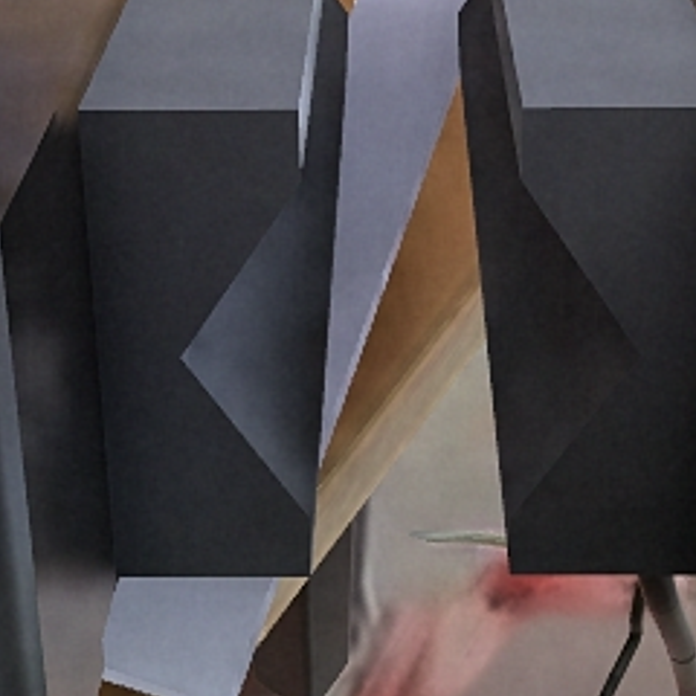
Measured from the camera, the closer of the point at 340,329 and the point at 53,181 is the point at 53,181.
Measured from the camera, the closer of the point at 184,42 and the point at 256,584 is the point at 184,42.
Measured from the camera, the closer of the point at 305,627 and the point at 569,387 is the point at 569,387.
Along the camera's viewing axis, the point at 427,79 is 11.8 cm out.
